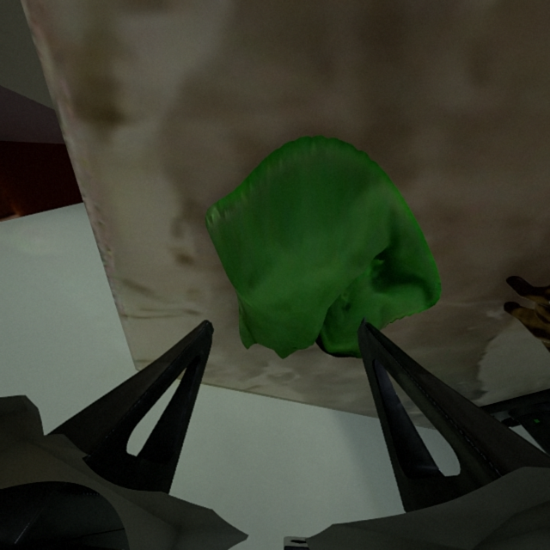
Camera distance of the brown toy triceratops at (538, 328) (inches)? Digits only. 5.0
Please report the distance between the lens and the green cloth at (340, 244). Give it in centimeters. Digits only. 8.5
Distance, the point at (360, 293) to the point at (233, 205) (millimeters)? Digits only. 99
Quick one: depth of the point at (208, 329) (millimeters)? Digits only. 99
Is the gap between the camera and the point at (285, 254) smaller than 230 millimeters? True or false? True
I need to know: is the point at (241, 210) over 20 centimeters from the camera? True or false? False
